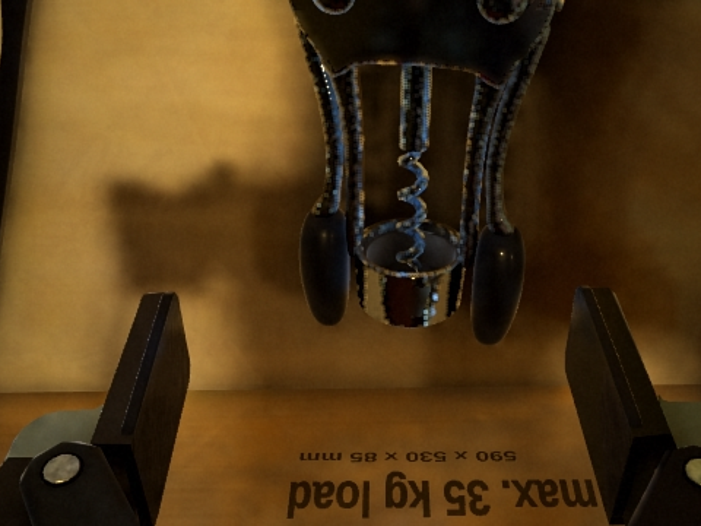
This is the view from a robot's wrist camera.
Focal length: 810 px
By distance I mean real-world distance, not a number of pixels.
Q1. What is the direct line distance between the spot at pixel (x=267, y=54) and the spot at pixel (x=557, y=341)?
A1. Around 12.3 centimetres

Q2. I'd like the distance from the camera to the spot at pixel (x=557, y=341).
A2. Around 24.7 centimetres

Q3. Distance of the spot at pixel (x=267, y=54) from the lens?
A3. Around 19.5 centimetres

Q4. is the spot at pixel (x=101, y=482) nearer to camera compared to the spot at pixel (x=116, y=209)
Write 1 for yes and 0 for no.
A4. 1

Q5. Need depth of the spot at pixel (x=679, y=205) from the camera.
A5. Around 21.6 centimetres

